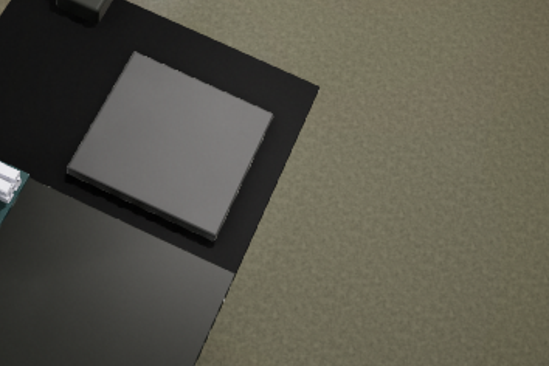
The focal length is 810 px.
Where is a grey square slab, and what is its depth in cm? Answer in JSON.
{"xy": [165, 123], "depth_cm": 127.6}
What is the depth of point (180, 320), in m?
1.180
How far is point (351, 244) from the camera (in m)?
2.067
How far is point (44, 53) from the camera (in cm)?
132.8
